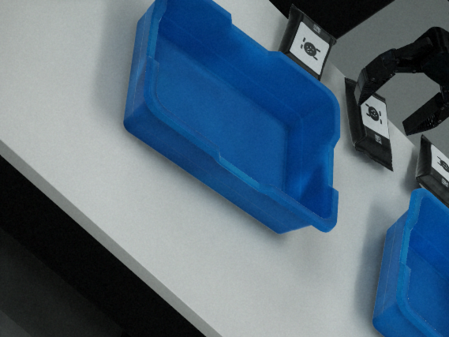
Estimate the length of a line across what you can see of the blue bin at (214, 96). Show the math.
True span ≈ 31.2 cm
Edges: (134, 41), (332, 177)
Apparent span = √((332 − 134)² + (177 − 41)²) = 240 px
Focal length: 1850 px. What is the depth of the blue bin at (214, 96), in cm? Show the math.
Distance = focal length × true span ÷ apparent span = 1850 × 31.2 ÷ 240 = 240.5 cm
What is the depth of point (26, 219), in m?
2.983
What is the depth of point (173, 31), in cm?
234.8
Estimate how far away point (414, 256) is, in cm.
255.9
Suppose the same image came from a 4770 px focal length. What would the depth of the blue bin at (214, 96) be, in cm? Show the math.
Distance = focal length × true span ÷ apparent span = 4770 × 31.2 ÷ 240 = 620.1 cm
